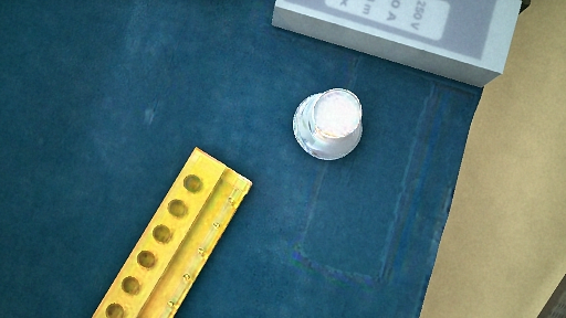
which farther the point at (129,10) vs the point at (348,115) ... The point at (129,10).
the yellow block seen at (171,273) depth from viewpoint ... 643 mm.
the point at (129,10) to the yellow block seen at (171,273) dist ... 303 mm.
3D distance between the white cup seen at (335,126) and the point at (432,152) ... 147 mm.
depth to the white cup seen at (335,126) ... 590 mm.
the point at (201,54) camera range ... 683 mm.
